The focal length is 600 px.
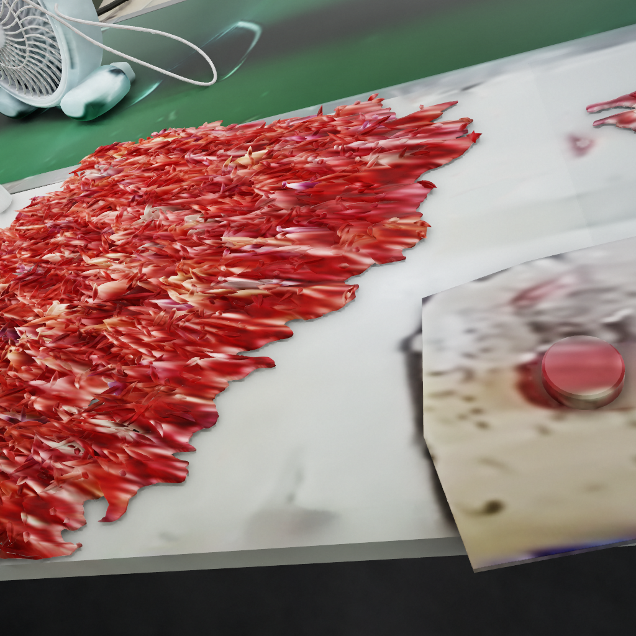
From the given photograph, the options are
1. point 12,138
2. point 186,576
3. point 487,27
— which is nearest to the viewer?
point 487,27

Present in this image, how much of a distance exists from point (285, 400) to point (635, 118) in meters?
0.33

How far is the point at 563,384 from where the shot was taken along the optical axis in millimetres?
316

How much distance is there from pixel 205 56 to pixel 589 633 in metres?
1.01

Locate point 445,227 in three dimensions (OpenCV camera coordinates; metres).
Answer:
(0.094, -0.067, 0.439)

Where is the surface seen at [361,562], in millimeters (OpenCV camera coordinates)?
(81, 452, 1102)

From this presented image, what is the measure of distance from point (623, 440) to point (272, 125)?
42.0cm

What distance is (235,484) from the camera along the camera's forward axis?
14.15 inches

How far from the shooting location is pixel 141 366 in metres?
0.42

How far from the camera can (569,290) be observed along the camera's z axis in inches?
14.37

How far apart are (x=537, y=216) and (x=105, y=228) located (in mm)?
357

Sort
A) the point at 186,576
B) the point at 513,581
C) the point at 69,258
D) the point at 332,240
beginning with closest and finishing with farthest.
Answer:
the point at 332,240
the point at 69,258
the point at 513,581
the point at 186,576

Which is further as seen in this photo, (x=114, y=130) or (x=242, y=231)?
(x=114, y=130)

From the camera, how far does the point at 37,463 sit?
39.3 centimetres

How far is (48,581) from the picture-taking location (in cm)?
127.3

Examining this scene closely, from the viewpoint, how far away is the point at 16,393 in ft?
1.45

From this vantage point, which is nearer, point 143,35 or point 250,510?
point 250,510

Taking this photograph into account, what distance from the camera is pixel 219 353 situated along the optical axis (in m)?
0.41

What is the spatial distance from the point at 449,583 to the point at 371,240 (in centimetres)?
81.4

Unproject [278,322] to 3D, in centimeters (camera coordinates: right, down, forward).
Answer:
(-2.8, 0.3, 42.5)

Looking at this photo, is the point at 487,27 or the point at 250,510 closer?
the point at 250,510

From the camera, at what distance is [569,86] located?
49.6 cm

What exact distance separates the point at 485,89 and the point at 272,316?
11.38 inches
